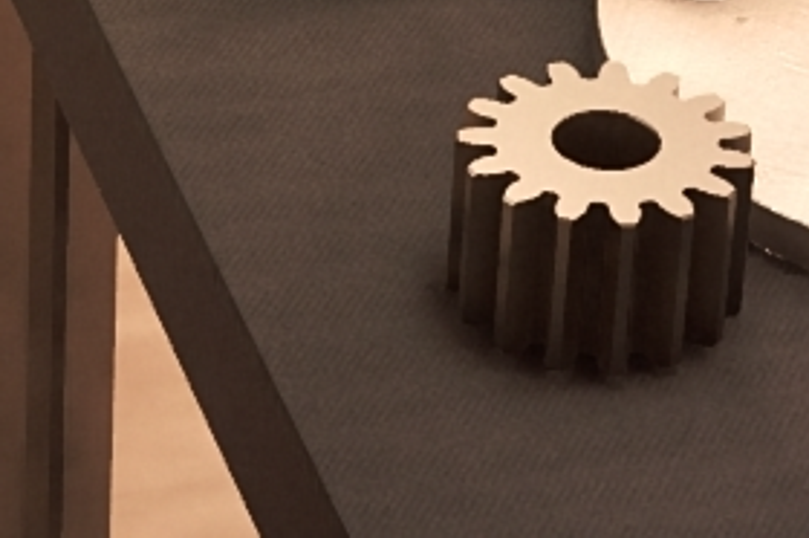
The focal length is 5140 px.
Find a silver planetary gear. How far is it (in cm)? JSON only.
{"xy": [631, 203], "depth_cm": 70.9}
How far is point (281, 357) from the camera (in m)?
0.715
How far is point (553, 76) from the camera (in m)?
0.736
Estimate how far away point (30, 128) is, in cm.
139.5
